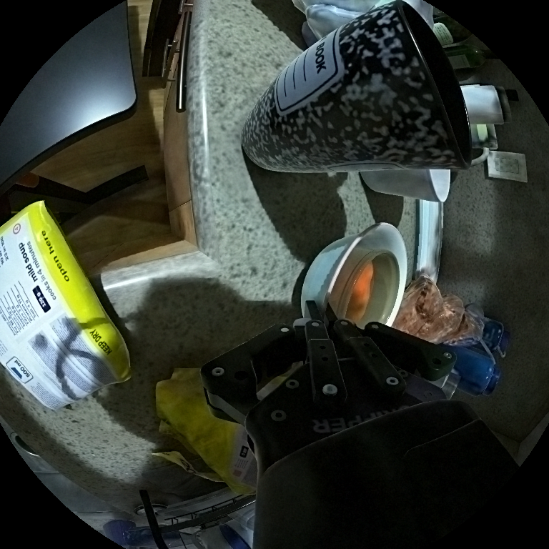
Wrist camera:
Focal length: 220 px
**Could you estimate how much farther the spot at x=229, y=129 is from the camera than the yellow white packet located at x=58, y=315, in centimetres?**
6.4 cm

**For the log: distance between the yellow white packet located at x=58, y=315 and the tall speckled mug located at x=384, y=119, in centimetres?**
20.2 cm

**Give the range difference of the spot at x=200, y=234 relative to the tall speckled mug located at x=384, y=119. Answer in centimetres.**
11.5 cm

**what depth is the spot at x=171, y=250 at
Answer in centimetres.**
35.9 cm

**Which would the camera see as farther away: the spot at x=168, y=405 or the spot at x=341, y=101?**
the spot at x=168, y=405

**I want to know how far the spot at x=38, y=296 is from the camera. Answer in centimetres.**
7.8 cm

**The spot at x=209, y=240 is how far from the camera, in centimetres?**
17.2 cm

